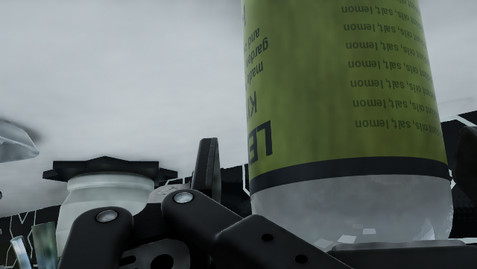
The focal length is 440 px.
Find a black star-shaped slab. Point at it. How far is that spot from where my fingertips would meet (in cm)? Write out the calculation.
Where the fingertips would meet: pixel (330, 145), depth ≈ 17.0 cm
Black star-shaped slab: pixel (65, 169), depth ≈ 49.5 cm
Ahead = object depth - fingertip depth = 49.5 - 17.0 = 32.5 cm
Right of the fingertips ≈ -23.1 cm
Down from the fingertips ≈ 3.6 cm
Straight-line distance = √(ahead² + right² + down²) = √(32.5² + (-23.1)² + 3.6²) = 40.0 cm
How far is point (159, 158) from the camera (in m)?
0.499
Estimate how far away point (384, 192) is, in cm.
12.2
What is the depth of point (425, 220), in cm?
12.5
